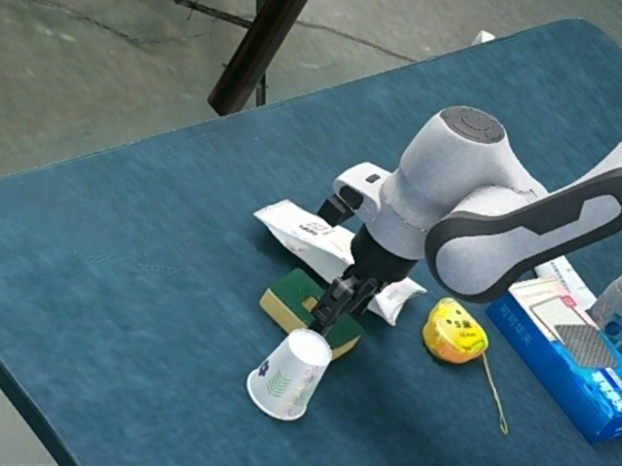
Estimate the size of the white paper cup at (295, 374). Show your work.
Real size ~ 10.4 cm
Edges: (261, 409), (327, 343)
Size in pixels = sqrt((327 - 261)**2 + (409 - 343)**2) = 93 px
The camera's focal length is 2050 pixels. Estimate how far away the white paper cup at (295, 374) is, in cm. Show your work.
Depth = focal length * real size / size in pixels = 2050 * 10.4 / 93 = 229.2 cm
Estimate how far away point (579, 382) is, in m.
2.48
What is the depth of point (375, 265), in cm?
229.7
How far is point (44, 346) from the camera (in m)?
2.23
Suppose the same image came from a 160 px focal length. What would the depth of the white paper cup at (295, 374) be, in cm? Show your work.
Depth = focal length * real size / size in pixels = 160 * 10.4 / 93 = 17.9 cm
